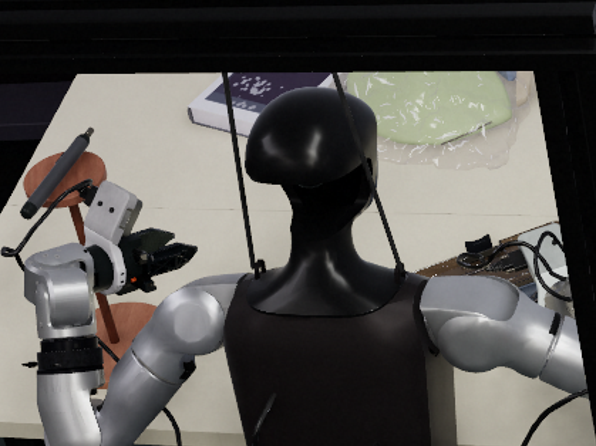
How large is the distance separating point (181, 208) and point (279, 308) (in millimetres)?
739

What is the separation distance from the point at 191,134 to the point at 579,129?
1.83 metres

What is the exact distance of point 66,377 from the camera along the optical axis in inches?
104.37

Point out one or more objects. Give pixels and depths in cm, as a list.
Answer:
- dark grey electric screwdriver [43, 188]: 285.0 cm

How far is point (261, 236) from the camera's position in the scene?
3.16 metres

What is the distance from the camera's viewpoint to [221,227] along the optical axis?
318.6cm

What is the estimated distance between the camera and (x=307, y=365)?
2.52 meters

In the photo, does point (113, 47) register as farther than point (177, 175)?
No

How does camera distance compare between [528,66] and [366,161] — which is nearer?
[528,66]

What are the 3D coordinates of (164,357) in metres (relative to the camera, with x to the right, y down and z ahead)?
(-0.133, 0.133, 2.608)

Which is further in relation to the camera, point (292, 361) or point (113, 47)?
point (292, 361)

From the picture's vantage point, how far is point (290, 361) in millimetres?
2526

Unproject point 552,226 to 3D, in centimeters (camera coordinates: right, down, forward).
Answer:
(26.7, 0.4, 276.1)

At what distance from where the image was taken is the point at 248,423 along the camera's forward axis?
2585mm

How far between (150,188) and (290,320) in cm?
80.0

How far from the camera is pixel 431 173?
3191mm

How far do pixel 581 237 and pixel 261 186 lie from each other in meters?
1.66

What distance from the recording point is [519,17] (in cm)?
150.5
